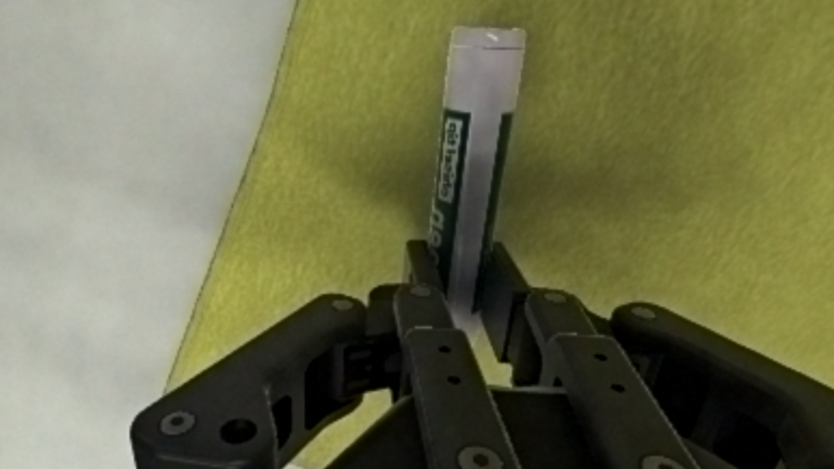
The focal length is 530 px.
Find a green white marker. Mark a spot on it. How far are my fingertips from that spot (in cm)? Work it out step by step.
Where the fingertips would meet: pixel (453, 267), depth ≈ 17.0 cm
Green white marker: pixel (467, 191), depth ≈ 14.1 cm
Ahead = object depth - fingertip depth = 14.1 - 17.0 = -2.9 cm
Right of the fingertips ≈ -0.2 cm
Down from the fingertips ≈ -2.0 cm
Distance = √(ahead² + right² + down²) = √((-2.9)² + (-0.2)² + (-2.0)²) = 3.5 cm
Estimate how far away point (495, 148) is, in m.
0.137
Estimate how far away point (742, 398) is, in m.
0.100
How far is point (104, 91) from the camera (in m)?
0.174
